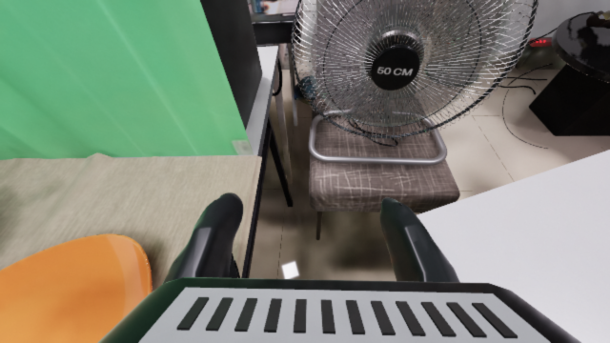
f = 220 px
[request] Camera-wise, the spot at (498, 139) or the fan at (396, 47), which is closer? Return JSON.
[reply] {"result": "fan at (396, 47)"}
[request] Quick one: how much further out is the spot at (413, 185) than the spot at (561, 318) in meters? Return JSON.
[reply] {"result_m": 0.454}
[request] I want the one farther from the camera, the spot at (344, 294) or the spot at (141, 294). Return JSON.
[reply] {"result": "spot at (141, 294)"}
